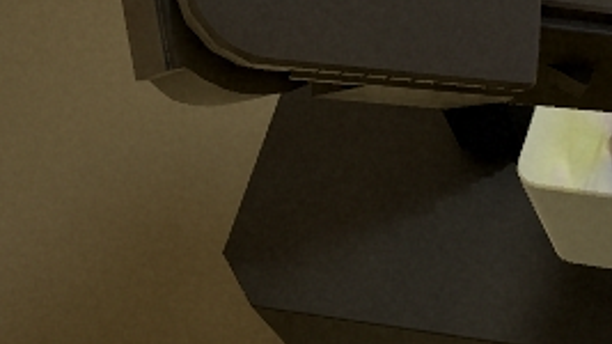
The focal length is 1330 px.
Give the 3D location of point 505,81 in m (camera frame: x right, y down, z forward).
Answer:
(0.088, -0.040, 0.586)

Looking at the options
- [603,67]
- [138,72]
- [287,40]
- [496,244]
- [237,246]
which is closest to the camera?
[287,40]

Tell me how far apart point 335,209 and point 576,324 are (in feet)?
1.08

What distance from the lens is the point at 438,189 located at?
154.6 centimetres

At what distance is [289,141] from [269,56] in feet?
3.64

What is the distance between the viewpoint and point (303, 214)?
1.60 meters

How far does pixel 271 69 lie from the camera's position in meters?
0.57

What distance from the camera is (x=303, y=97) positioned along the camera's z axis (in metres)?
1.69

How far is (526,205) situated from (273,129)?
354 millimetres

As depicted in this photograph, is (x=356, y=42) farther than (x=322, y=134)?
No

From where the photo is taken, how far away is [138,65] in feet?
1.99

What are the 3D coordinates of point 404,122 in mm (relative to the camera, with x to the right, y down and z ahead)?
(119, -60, 1611)

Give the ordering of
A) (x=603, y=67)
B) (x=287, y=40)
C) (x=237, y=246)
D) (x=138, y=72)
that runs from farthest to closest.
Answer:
(x=237, y=246)
(x=603, y=67)
(x=138, y=72)
(x=287, y=40)

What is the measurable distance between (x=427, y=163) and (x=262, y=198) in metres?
0.21

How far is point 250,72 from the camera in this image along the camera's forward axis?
56.9cm

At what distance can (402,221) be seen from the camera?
154.1 cm

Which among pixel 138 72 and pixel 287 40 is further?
pixel 138 72

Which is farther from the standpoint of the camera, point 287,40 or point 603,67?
point 603,67

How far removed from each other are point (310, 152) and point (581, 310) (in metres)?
0.41

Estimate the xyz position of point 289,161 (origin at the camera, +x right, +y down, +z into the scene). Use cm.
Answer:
(-2.0, -1.3, 164.3)

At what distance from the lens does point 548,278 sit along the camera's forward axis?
56.58 inches

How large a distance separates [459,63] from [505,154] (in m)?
0.97

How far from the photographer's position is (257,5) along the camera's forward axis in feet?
1.80
